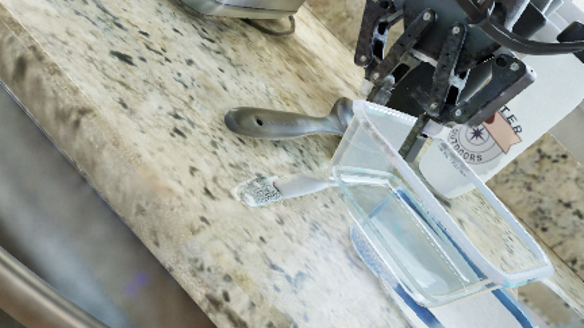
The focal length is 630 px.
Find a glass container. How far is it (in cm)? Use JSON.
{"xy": [400, 201], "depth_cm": 39.9}
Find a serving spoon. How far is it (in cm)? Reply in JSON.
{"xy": [265, 119], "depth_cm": 45.6}
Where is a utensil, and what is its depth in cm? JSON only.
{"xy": [266, 193], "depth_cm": 40.4}
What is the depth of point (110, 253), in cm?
36.9
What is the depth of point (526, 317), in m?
0.541
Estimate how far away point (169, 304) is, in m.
0.360
